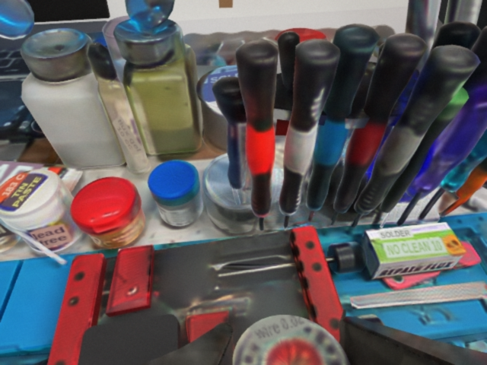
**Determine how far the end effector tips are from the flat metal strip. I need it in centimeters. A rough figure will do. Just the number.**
13

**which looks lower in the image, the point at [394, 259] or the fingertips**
the fingertips

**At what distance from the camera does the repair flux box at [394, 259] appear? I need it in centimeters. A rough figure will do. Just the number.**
16

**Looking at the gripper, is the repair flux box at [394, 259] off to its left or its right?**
right

